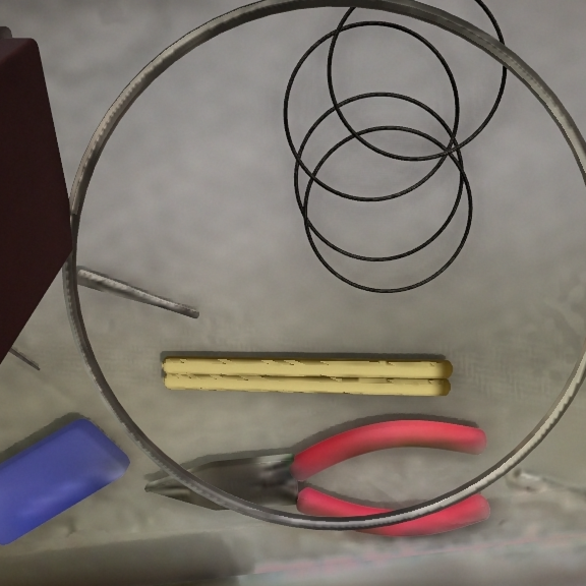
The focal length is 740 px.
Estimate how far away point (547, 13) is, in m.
0.25
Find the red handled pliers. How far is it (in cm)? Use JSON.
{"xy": [243, 475], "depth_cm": 29.5}
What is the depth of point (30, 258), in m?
0.07
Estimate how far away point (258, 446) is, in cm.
30.0
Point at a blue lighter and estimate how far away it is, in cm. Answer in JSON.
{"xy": [56, 461], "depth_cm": 29.2}
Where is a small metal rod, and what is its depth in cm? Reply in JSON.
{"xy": [83, 275], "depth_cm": 27.4}
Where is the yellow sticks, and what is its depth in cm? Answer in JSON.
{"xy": [210, 372], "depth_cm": 28.2}
